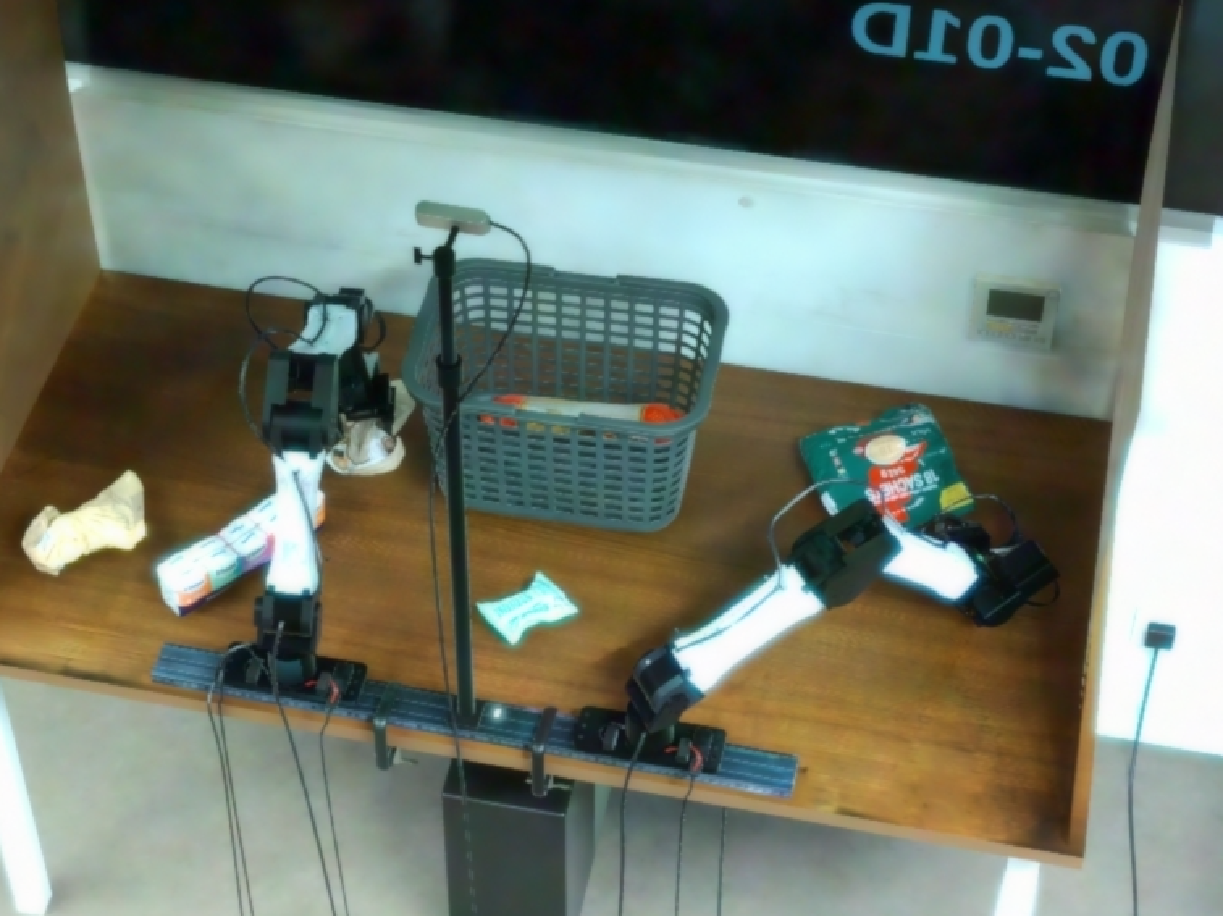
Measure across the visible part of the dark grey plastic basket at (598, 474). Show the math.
Real size ≈ 36.1 cm
Opposite edges: (572, 523), (607, 276)
Apparent size = √((607 - 572)² + (523 - 276)²) = 249 px
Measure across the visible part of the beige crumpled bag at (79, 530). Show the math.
Real size ≈ 18.5 cm
Opposite edges: (27, 554), (143, 503)
Apparent size = √((143 - 27)² + (554 - 503)²) = 127 px
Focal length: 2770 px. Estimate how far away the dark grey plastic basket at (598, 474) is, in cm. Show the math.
Distance from the camera = focal length × real size / apparent size = 2770 × 36.1 / 249 = 401.6 cm
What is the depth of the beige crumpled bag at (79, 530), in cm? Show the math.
Distance from the camera = focal length × real size / apparent size = 2770 × 18.5 / 127 = 403.5 cm
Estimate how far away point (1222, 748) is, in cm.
461.5
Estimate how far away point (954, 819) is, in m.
3.659
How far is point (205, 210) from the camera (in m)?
4.319
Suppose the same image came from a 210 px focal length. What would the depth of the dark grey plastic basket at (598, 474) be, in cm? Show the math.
Distance from the camera = focal length × real size / apparent size = 210 × 36.1 / 249 = 30.4 cm
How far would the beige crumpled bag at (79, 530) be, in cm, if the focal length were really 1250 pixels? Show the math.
Distance from the camera = focal length × real size / apparent size = 1250 × 18.5 / 127 = 182.1 cm
